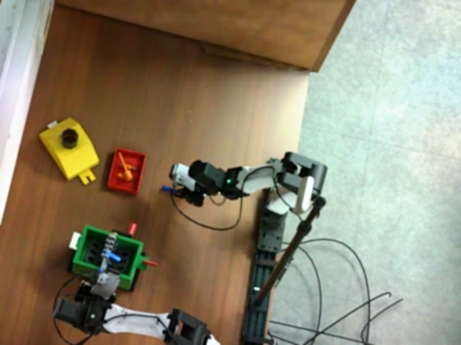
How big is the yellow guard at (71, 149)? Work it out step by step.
Physical span ≈ 21.3 cm
Edges: (53, 122), (92, 180)
Span in pixels = √((92 - 53)² + (180 - 122)²) = 70 px
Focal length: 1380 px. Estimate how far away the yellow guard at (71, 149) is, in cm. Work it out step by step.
Depth = focal length · physical span / span in pixels = 1380 · 21.3 / 70 = 419.9 cm
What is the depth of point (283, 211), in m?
3.842
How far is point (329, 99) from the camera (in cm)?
502.0
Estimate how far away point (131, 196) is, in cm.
400.7
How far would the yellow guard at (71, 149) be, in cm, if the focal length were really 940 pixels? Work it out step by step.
Depth = focal length · physical span / span in pixels = 940 · 21.3 / 70 = 286.0 cm
